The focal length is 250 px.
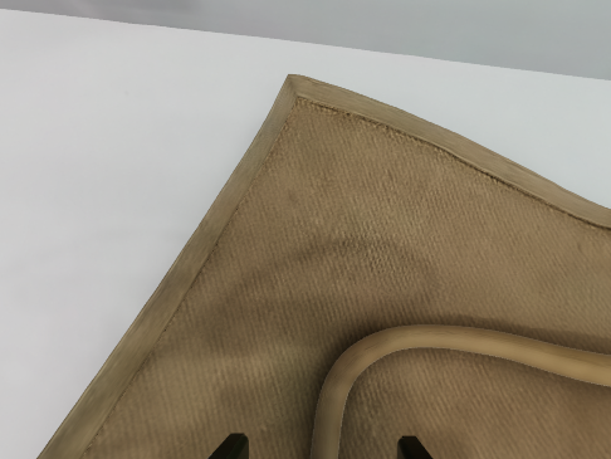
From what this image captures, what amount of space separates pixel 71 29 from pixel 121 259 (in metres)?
0.281

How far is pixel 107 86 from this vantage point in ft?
0.920

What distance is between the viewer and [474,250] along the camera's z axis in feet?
0.455

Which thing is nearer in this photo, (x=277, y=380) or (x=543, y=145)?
(x=277, y=380)

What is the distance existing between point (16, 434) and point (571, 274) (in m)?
0.353

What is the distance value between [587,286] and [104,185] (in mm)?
354

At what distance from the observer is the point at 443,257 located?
0.456 feet

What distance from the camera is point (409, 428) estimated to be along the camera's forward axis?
10.8 cm

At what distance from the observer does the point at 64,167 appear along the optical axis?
24.5cm

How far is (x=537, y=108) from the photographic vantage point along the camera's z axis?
212 millimetres

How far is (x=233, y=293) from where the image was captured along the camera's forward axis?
0.459 ft

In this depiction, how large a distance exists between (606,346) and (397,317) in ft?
0.360

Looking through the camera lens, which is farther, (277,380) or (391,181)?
(391,181)

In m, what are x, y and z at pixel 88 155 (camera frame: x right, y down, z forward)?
(-0.182, -0.059, 0.247)

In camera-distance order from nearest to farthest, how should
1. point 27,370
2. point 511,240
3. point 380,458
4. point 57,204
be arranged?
1. point 380,458
2. point 511,240
3. point 27,370
4. point 57,204

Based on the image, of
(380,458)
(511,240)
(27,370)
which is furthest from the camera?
(27,370)

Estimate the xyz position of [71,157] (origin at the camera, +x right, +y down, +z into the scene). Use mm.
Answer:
(-197, -57, 248)

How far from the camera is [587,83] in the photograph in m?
0.217

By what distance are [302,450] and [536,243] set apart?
182 millimetres

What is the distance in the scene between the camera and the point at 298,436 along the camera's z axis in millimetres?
116

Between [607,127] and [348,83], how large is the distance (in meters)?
0.234

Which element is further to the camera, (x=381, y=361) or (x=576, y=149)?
(x=576, y=149)

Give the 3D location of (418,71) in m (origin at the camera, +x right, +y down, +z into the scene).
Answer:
(0.114, -0.150, 0.246)
